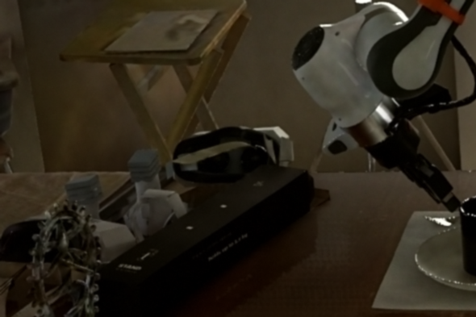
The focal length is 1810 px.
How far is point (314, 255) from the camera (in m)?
2.674
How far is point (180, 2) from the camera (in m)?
4.514
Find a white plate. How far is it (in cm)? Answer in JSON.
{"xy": [444, 266], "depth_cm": 257.1}
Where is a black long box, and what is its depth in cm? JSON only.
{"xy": [272, 192], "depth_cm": 273.6}
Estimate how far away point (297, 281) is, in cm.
259.1
